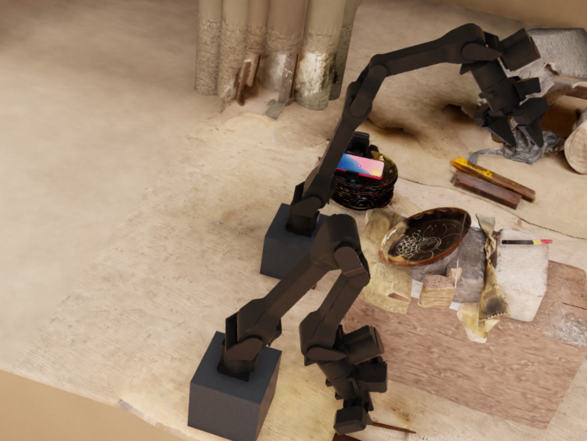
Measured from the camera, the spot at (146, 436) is 1.6 m away.
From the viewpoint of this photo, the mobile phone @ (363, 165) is 2.1 m away.
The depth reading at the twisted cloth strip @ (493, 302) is 1.5 m.
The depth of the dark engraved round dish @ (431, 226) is 1.6 m.
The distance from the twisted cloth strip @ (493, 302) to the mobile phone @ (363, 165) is 0.7 m.
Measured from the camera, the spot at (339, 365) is 1.5 m away.
